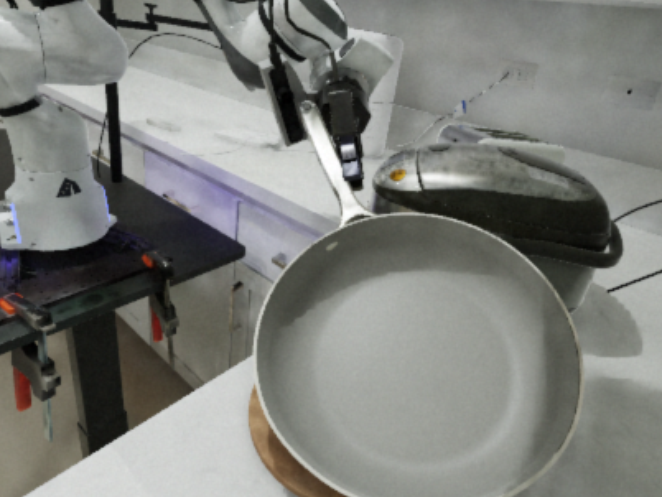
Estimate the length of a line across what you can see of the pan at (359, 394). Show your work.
Physical span ~ 26.1 cm
Edges: (285, 268), (554, 463)
Span in pixels = sqrt((554 - 285)**2 + (463 - 268)**2) = 332 px
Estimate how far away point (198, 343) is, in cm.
127.8
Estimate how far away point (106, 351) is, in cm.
79.4
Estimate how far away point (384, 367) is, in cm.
36.8
